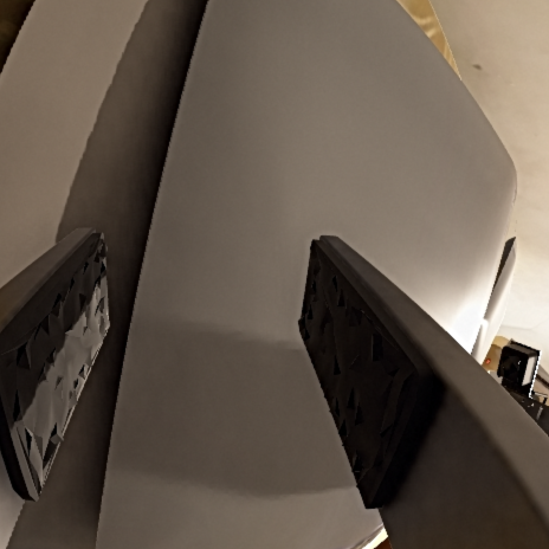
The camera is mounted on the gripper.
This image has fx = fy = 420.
From the viewpoint of this photo, the spot at pixel column 302, row 118 is 12.3 centimeters away.
distance from the spot at pixel column 289, row 438 to the spot at pixel column 65, row 207 is roughly 11.0 centimeters
For the spot at pixel column 65, row 207 versus the spot at pixel column 439, row 107, the deeper object is the spot at pixel column 439, row 107.
The camera sees the spot at pixel column 174, row 262 at a depth of 11.2 centimeters.
The spot at pixel column 289, row 438 appears at a camera distance of 14.7 centimeters.
The spot at pixel column 136, row 153 sits 11.2 centimeters from the camera.
The spot at pixel column 183, row 354 appears at a camera distance of 11.7 centimeters.
